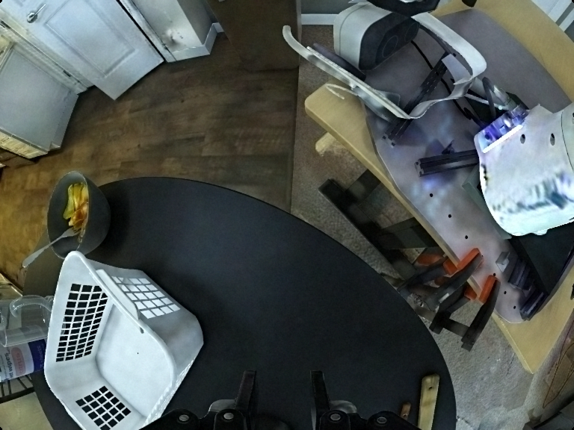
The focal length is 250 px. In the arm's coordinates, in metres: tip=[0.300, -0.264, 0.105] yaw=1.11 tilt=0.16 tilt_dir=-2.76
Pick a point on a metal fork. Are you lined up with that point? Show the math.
Metal fork: pixel (25, 264)
Going straight down, the gripper lands at: (301, 316)
Offset right in the picture ≈ -0.415 m
Offset up in the picture ≈ 0.037 m
Picture right, in the arm's axes = (cos(yaw), sin(yaw)) = (cos(1.11), sin(1.11)) = (0.445, 0.896)
Picture up, in the arm's axes = (-sin(yaw), cos(yaw)) = (-0.896, 0.445)
Move = offset right × picture right + offset up × picture up = -0.415 × (0.445, 0.896) + 0.037 × (-0.896, 0.445) = (-0.218, -0.355) m
Target = tip + move = (0.300, -0.264) + (-0.218, -0.355) = (0.082, -0.619) m
Length of the move = √((-0.218)² + (-0.355)²) = 0.417 m
Lined up (within 0.02 m)? 0.417 ≥ 0.02, so no
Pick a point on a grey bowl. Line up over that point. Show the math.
Grey bowl: pixel (97, 217)
Going straight down, the gripper lands at: (301, 316)
Offset right in the picture ≈ -0.285 m
Offset up in the picture ≈ 0.118 m
Picture right, in the arm's axes = (cos(yaw), sin(yaw)) = (cos(1.11), sin(1.11)) = (0.445, 0.896)
Picture up, in the arm's axes = (-sin(yaw), cos(yaw)) = (-0.896, 0.445)
Move = offset right × picture right + offset up × picture up = -0.285 × (0.445, 0.896) + 0.118 × (-0.896, 0.445) = (-0.233, -0.203) m
Target = tip + move = (0.300, -0.264) + (-0.233, -0.203) = (0.067, -0.467) m
Length of the move = √((-0.233)² + (-0.203)²) = 0.309 m
Lined up before moving (within 0.02 m)? 0.309 ≥ 0.02, so no
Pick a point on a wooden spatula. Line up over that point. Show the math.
Wooden spatula: pixel (426, 416)
Going straight down, the gripper lands at: (301, 316)
Offset right in the picture ≈ 0.181 m
Offset up in the picture ≈ -0.168 m
Picture right, in the arm's axes = (cos(yaw), sin(yaw)) = (cos(1.11), sin(1.11)) = (0.445, 0.896)
Picture up, in the arm's axes = (-sin(yaw), cos(yaw)) = (-0.896, 0.445)
Move = offset right × picture right + offset up × picture up = 0.181 × (0.445, 0.896) + (-0.168) × (-0.896, 0.445) = (0.231, 0.087) m
Target = tip + move = (0.300, -0.264) + (0.231, 0.087) = (0.531, -0.177) m
Length of the move = √(0.231² + 0.087²) = 0.247 m
Lined up before moving (within 0.02 m)? 0.247 ≥ 0.02, so no
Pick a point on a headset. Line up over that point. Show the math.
Headset: pixel (384, 32)
Going straight down, the gripper lands at: (301, 316)
Offset right in the picture ≈ 0.122 m
Offset up in the picture ≈ 0.354 m
Picture right, in the arm's axes = (cos(yaw), sin(yaw)) = (cos(1.11), sin(1.11)) = (0.445, 0.896)
Picture up, in the arm's axes = (-sin(yaw), cos(yaw)) = (-0.896, 0.445)
Move = offset right × picture right + offset up × picture up = 0.122 × (0.445, 0.896) + 0.354 × (-0.896, 0.445) = (-0.263, 0.267) m
Target = tip + move = (0.300, -0.264) + (-0.263, 0.267) = (0.037, 0.003) m
Length of the move = √((-0.263)² + 0.267²) = 0.375 m
Lined up before moving (within 0.02 m)? 0.375 ≥ 0.02, so no
